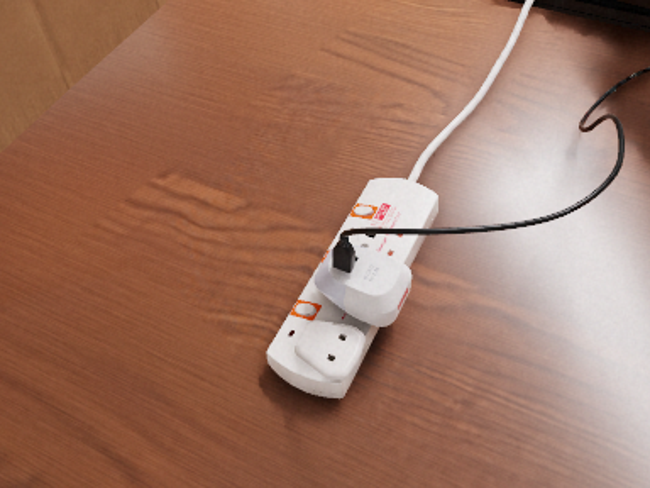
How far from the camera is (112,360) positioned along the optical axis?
55.2 cm

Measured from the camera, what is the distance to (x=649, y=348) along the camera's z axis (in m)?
0.527

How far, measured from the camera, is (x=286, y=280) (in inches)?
23.13

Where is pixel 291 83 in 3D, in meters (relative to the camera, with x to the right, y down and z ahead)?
(-0.035, -0.171, 0.742)

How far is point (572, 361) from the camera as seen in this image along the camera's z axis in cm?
52.5

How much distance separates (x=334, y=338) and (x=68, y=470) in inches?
8.45

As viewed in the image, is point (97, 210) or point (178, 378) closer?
point (178, 378)

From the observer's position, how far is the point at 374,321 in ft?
1.692

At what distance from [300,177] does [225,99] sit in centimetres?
14.3

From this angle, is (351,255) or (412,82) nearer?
(351,255)

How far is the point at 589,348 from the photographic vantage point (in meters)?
0.531

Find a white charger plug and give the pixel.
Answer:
(378, 302)

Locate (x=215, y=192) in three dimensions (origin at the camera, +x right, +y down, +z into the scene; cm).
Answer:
(-10.3, -4.9, 65.4)

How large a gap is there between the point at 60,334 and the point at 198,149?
22.7cm

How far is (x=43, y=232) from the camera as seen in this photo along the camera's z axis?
25.12 inches

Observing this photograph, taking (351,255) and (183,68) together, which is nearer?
(351,255)

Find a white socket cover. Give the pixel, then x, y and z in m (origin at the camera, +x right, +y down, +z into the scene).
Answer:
(330, 346), at (0.004, 0.076, 0.511)

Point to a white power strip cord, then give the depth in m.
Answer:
(486,87), 0.706 m

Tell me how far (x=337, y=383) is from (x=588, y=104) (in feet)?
1.307

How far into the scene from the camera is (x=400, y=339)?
546mm
